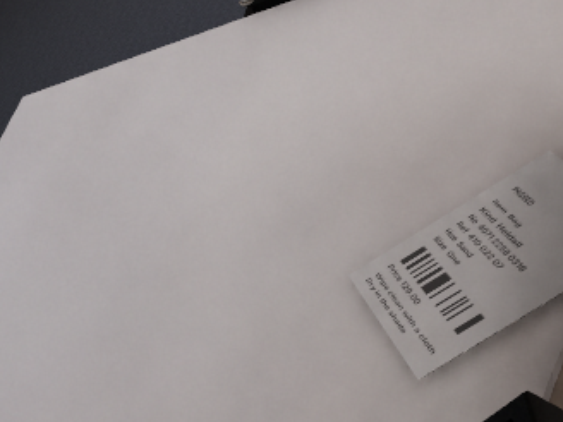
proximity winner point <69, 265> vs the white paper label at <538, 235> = white paper label at <538, 235>
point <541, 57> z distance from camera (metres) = 0.300
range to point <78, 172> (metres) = 0.405
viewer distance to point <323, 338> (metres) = 0.251
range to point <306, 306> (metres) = 0.265
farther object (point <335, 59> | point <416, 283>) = point <335, 59>
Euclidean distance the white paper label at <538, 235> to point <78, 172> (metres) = 0.273
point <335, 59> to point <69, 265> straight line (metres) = 0.181
